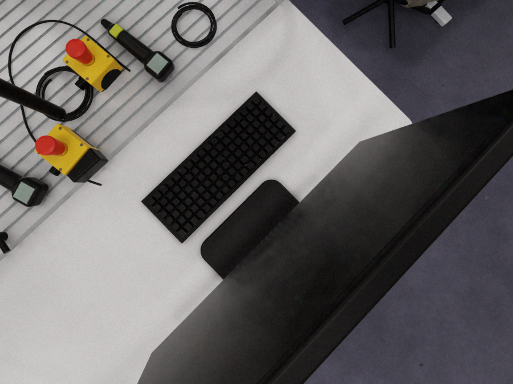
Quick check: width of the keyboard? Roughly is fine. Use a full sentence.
The real-world width of the keyboard is close to 5 in.
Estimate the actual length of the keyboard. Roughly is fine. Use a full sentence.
The actual length of the keyboard is close to 14 in.
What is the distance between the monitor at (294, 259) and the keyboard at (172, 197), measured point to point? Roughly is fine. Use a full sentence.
Taking depth into account, the monitor at (294, 259) and the keyboard at (172, 197) are 14 in apart.
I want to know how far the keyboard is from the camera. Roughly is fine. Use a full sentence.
The keyboard sits 24 in from the camera.
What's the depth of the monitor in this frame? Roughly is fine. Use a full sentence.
Relative to the camera, the monitor sits at a depth of 13 in.
